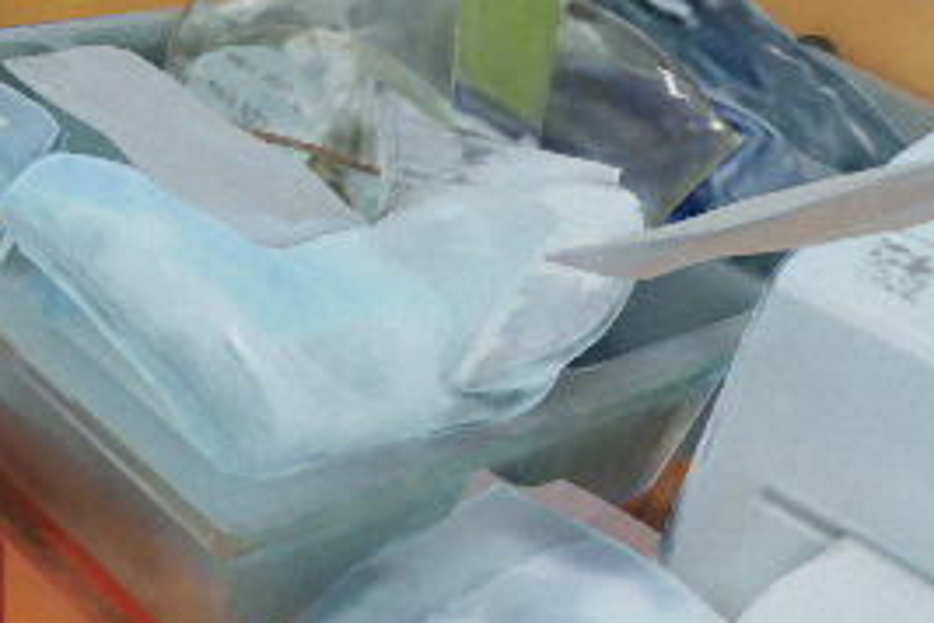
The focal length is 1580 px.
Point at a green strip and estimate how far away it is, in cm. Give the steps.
Location: (505, 75)
Endpoints: (458, 9), (559, 16)
Span in the image = sqrt((559 - 458)^2 + (16 - 9)^2) = 101 px
Real span: about 3.0 cm
Depth = focal length * real span / span in the image = 1580 * 3.0 / 101 = 46.9 cm
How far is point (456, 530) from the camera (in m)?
0.459
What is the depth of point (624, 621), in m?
0.442
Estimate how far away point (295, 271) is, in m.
0.426
